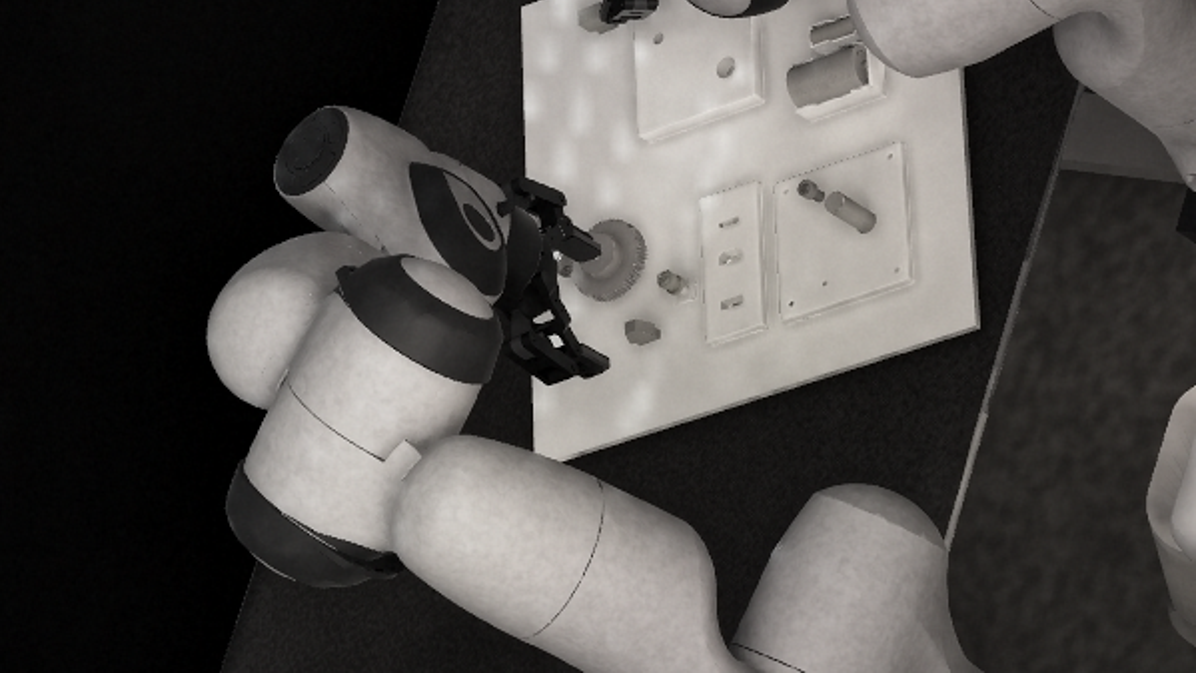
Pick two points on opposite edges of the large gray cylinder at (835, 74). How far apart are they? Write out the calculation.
Real size ≈ 6.1 cm
Opposite edges: (788, 90), (866, 64)
Apparent size = √((866 − 788)² + (90 − 64)²) = 82 px
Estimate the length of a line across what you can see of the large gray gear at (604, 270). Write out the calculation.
Real size ≈ 6.1 cm
Opposite edges: (591, 297), (629, 223)
Apparent size = √((629 − 591)² + (297 − 223)²) = 83 px
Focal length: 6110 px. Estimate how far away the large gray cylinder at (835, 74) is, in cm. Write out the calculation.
Distance = focal length × real size ÷ apparent size = 6110 × 6.1 ÷ 82 = 454.5 cm
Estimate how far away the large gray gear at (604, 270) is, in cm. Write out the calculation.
Distance = focal length × real size ÷ apparent size = 6110 × 6.1 ÷ 83 = 449.0 cm
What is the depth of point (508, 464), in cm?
372.0
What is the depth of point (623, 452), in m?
4.46
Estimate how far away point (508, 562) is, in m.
3.71
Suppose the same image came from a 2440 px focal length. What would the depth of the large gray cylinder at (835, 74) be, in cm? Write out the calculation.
Distance = focal length × real size ÷ apparent size = 2440 × 6.1 ÷ 82 = 181.5 cm
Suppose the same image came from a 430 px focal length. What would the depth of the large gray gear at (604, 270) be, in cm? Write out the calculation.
Distance = focal length × real size ÷ apparent size = 430 × 6.1 ÷ 83 = 31.6 cm
